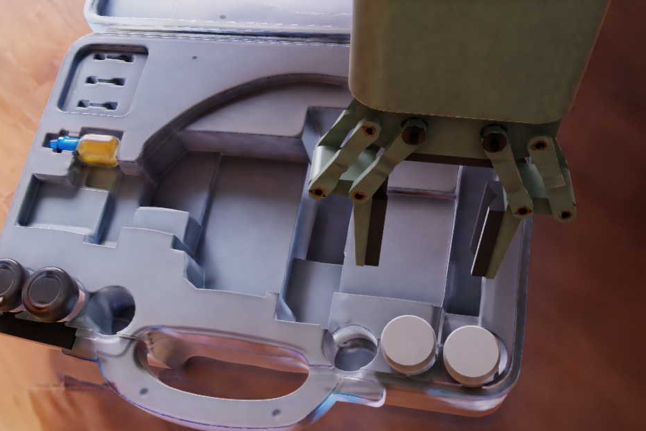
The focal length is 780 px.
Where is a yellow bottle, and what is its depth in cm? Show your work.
Location: (100, 151)
Edge pixels: (95, 165), (98, 134)
Size in pixels = √((98 - 95)² + (165 - 134)²) = 31 px
Real size ≈ 2.4 cm
Distance = focal length · real size / size in pixels = 780 · 2.4 / 31 = 60.4 cm
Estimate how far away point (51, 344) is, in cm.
52.2
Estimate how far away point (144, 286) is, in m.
0.524
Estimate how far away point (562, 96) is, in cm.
31.6
